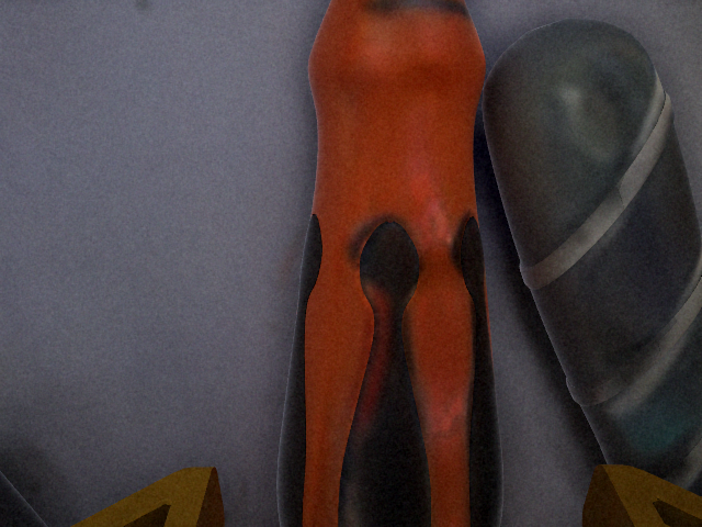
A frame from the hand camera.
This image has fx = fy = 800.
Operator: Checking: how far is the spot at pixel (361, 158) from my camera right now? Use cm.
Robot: 10.4 cm
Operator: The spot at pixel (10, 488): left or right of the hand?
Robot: left
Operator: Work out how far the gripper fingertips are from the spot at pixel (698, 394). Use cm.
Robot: 4.4 cm
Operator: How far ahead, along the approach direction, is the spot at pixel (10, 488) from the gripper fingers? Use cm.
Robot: 0.6 cm
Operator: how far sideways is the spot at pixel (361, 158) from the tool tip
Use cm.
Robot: 0.6 cm to the left
